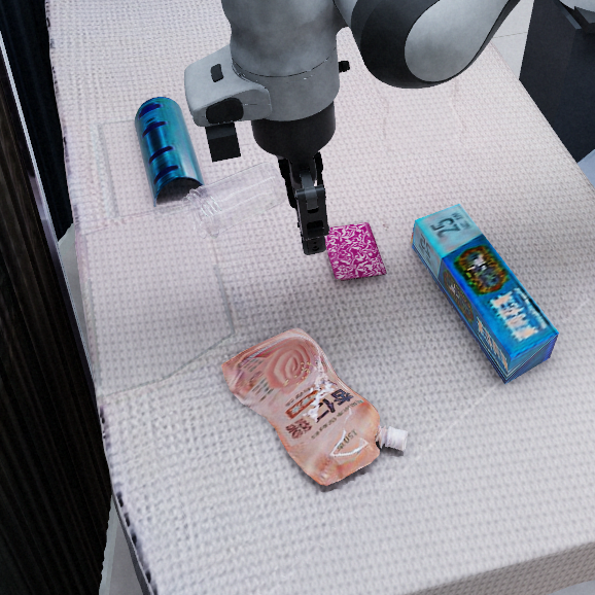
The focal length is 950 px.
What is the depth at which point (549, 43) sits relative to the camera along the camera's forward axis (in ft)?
5.018

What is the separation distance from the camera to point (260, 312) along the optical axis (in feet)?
3.481

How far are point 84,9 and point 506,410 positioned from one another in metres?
0.934

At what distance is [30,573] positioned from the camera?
112.4 cm

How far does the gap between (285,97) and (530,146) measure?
1.891 feet

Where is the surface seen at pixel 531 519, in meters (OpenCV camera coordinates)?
(0.217, 0.206, 0.890)

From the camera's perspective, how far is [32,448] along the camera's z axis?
1.135 meters

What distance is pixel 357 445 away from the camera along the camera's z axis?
3.044 feet

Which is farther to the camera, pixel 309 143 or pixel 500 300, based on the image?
pixel 500 300

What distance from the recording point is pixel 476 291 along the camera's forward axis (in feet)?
3.338

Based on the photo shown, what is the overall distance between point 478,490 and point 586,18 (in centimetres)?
83.6

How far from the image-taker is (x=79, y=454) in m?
1.388

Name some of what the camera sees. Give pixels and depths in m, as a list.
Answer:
- teal half cylinder [160,140]: 1.203 m
- clear plastic container [246,198]: 1.117 m
- pink patterned rectangle [353,247]: 1.120 m
- orange spout pouch [298,398]: 0.964 m
- blue cardboard box [490,292]: 1.016 m

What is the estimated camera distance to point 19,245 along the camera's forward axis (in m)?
1.084

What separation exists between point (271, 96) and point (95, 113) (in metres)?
0.598

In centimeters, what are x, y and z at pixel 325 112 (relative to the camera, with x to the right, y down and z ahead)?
(2.4, -15.8, 80.9)

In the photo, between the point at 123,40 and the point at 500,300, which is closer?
the point at 500,300

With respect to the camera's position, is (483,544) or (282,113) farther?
(483,544)
